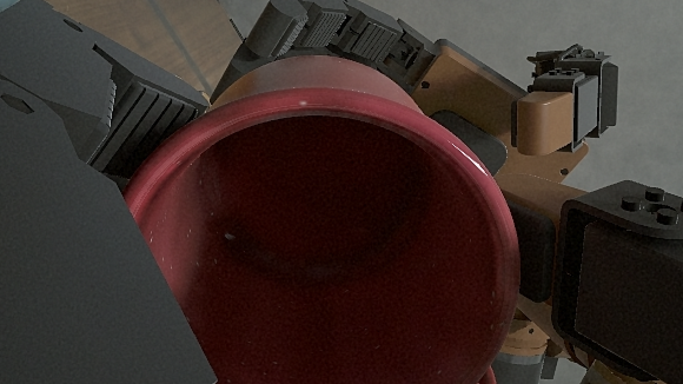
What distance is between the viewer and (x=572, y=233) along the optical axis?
0.452 feet

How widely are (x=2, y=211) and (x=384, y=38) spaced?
32.6 centimetres

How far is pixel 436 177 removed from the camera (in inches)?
7.67

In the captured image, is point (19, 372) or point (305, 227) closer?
point (19, 372)

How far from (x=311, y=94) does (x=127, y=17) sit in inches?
23.74

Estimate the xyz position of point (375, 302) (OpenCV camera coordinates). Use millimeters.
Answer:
(11, 35, 197)

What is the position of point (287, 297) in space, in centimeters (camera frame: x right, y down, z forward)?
(-1.7, 3.5, 20.6)

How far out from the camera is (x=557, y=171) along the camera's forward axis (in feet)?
1.302

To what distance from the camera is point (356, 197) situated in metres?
0.210

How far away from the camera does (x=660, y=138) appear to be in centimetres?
96.5

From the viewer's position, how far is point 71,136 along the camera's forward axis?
8.9 centimetres

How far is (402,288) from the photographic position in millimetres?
193

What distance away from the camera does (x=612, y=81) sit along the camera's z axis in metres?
0.321

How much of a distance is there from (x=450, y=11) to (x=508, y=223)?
0.850 metres

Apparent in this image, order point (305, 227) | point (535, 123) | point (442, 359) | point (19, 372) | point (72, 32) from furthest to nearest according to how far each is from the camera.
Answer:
point (535, 123)
point (305, 227)
point (442, 359)
point (72, 32)
point (19, 372)

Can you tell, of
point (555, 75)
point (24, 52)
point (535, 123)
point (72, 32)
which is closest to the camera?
point (24, 52)

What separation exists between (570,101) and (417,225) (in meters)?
0.119

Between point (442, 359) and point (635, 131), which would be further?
point (635, 131)

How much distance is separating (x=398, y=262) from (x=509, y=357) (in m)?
0.537

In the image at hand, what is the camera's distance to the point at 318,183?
8.17 inches

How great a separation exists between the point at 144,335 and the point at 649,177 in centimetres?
107.7

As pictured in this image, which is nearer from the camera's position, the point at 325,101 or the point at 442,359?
the point at 325,101

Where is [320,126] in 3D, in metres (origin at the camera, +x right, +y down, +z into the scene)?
(-0.006, -0.021, 0.201)
